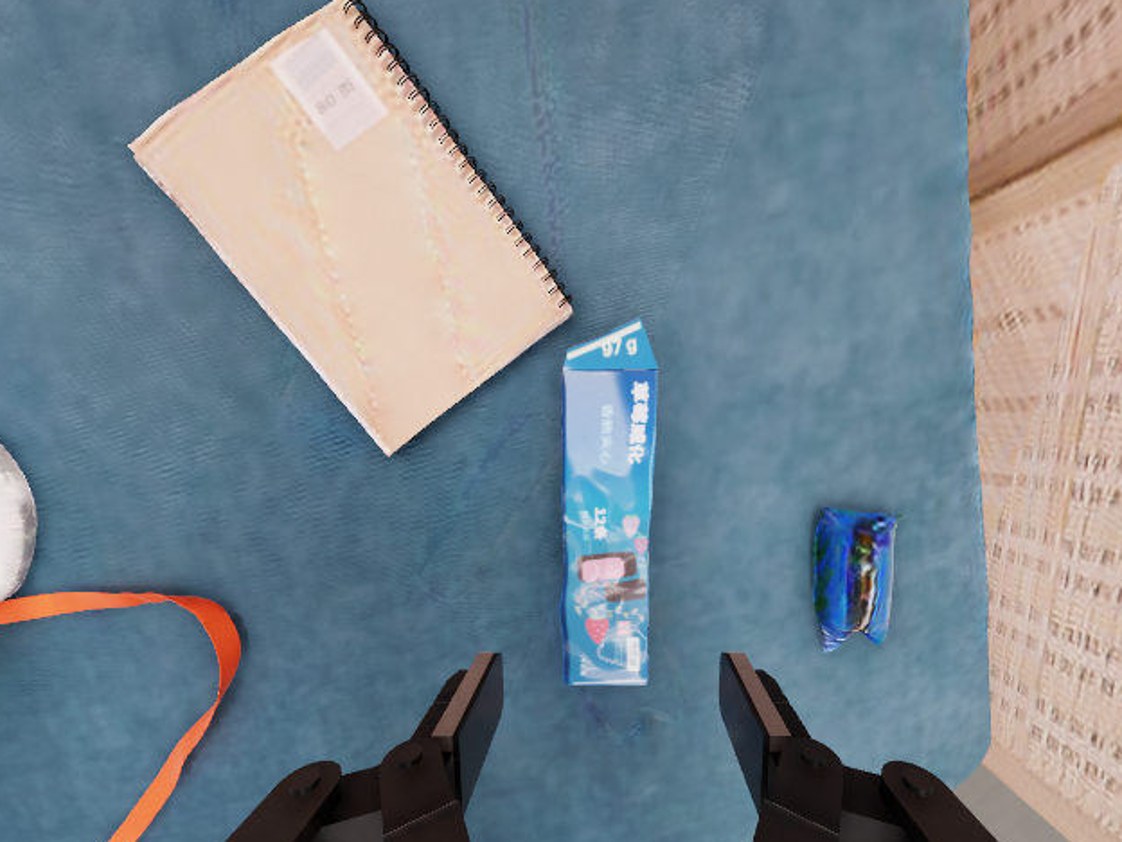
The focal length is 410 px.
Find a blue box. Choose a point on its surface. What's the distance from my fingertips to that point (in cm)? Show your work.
Where the fingertips would meet: at (611, 678), depth ≈ 13.5 cm
Blue box: at (597, 580), depth ≈ 24.9 cm
Ahead = object depth − fingertip depth = 24.9 − 13.5 = 11.4 cm
Right of the fingertips ≈ -0.8 cm
Down from the fingertips ≈ 0.1 cm
Distance = √(ahead² + right² + down²) = √(11.4² + (-0.8)² + 0.1²) = 11.4 cm
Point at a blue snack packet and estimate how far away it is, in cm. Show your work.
Location: (865, 558)
Edges: (848, 636), (860, 512)
Size in the image = √((860 − 848)² + (636 − 512)²) = 125 px
Real size ≈ 9.1 cm
Distance from the camera = focal length × real size ÷ size in the image = 410 × 9.1 ÷ 125 = 29.8 cm
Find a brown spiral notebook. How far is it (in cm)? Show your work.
Location: (267, 166)
Edges: (256, 300), (462, 142)
Size in the image = √((462 − 256)² + (300 − 142)²) = 260 px
Real size ≈ 15.3 cm
Distance from the camera = focal length × real size ÷ size in the image = 410 × 15.3 ÷ 260 = 24.1 cm
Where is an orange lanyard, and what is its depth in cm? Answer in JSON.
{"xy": [196, 605], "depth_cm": 26.1}
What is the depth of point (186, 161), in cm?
22.6
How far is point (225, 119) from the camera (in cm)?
22.6
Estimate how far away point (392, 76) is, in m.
0.233
